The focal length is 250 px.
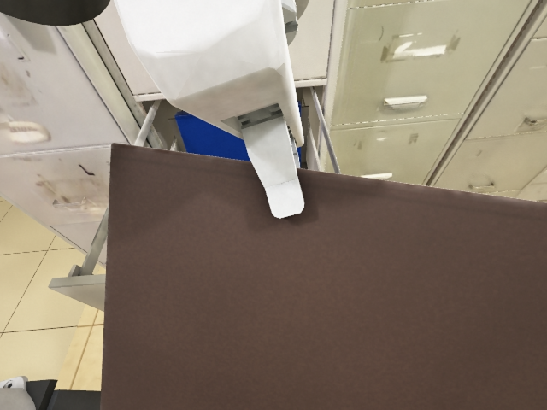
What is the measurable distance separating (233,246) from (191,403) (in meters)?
0.119

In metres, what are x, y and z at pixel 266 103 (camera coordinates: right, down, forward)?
(-0.003, -0.035, 0.087)

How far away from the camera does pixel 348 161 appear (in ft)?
3.062

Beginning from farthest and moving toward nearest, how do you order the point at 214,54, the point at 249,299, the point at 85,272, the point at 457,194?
the point at 85,272 → the point at 249,299 → the point at 457,194 → the point at 214,54

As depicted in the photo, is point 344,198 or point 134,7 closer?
point 134,7

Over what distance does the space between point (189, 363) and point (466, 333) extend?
171 millimetres

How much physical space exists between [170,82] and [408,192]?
4.90 inches

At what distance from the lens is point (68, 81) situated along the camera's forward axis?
484 millimetres

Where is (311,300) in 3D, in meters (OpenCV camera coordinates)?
(0.023, 0.058, 0.150)

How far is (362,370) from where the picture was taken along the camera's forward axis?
151 millimetres

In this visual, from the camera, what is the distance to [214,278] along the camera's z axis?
0.158 meters

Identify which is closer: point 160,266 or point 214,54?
point 214,54

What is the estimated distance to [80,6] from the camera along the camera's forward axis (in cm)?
17.3

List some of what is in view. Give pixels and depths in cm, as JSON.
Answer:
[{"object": "open grey file drawer", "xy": [91, 284], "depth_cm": 31.5}]

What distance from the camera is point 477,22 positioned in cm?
60.7

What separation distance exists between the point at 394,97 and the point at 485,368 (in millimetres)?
772

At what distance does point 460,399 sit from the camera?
0.474 ft

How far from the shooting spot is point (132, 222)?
162 millimetres
